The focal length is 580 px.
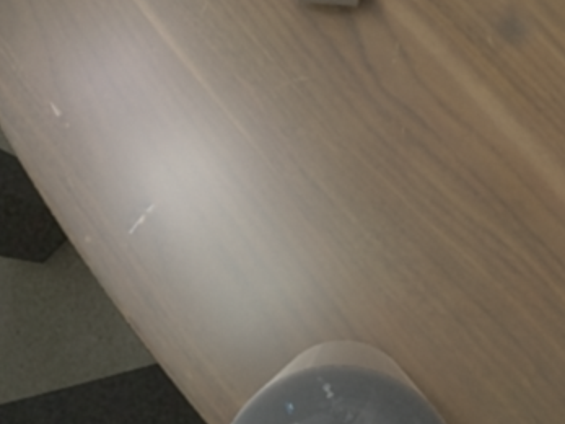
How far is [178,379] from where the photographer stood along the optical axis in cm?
28.7

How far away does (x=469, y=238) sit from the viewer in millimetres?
282

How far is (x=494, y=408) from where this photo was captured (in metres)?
0.266

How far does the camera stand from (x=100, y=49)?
0.323m

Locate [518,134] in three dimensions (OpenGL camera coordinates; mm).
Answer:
(123, 41, -287)

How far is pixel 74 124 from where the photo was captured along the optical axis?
12.46 inches

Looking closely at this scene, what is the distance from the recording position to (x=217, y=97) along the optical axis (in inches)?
12.16

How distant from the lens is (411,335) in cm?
27.8

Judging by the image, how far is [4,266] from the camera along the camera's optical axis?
48.83 inches

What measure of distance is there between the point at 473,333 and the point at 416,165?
9.0 cm

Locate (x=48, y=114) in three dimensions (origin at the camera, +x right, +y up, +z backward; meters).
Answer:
(-0.137, 0.056, -0.320)

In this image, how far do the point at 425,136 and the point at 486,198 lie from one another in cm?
4.5

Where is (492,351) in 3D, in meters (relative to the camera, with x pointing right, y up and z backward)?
(0.103, -0.070, -0.271)

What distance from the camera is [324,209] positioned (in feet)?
0.959
